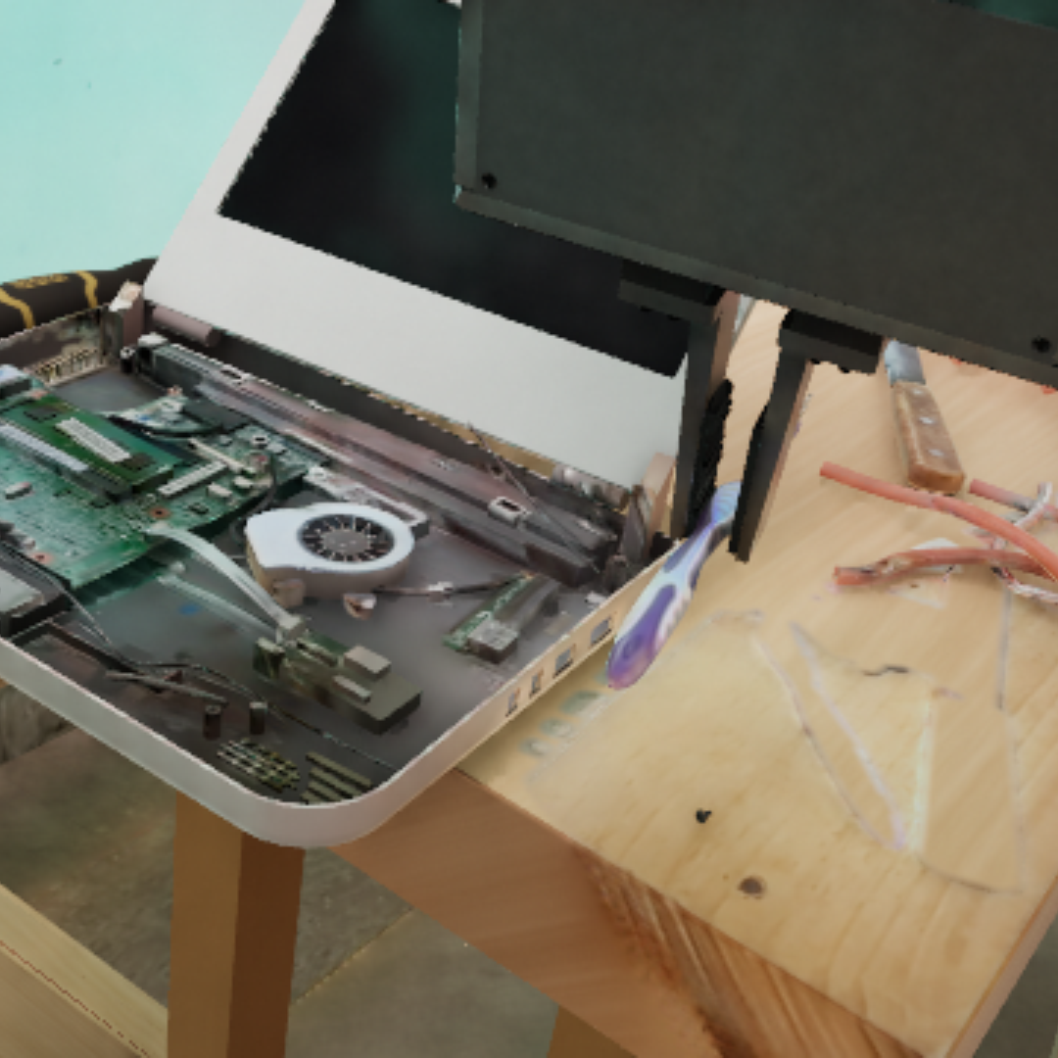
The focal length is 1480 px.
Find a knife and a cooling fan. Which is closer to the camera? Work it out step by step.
Knife: at (927, 471), depth ~ 67.4 cm
Cooling fan: at (310, 562), depth ~ 50.9 cm
Depths: 50.9 < 67.4
Closer to the camera: cooling fan
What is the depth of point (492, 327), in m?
0.584
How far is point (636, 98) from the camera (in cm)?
35.1
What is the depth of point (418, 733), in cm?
46.3
